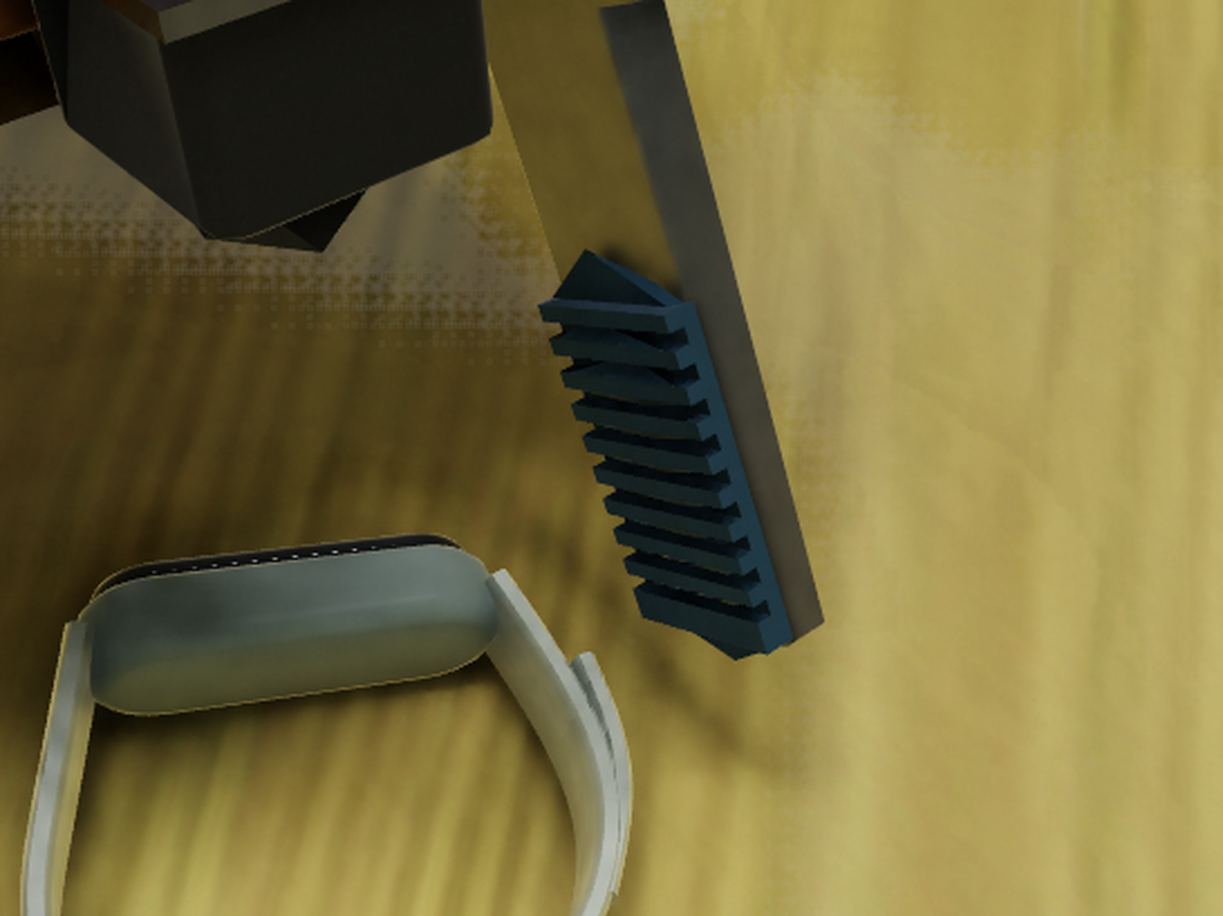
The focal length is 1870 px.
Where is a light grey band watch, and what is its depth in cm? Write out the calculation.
Pixel: (216, 605)
Endpoints: (24, 842), (627, 842)
Size in pixels = 627 − 24 = 603 px
True size ≈ 6.3 cm
Distance = focal length × true size ÷ size in pixels = 1870 × 6.3 ÷ 603 = 19.5 cm
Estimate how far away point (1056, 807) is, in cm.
24.5
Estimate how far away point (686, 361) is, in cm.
19.2
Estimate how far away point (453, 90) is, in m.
0.131
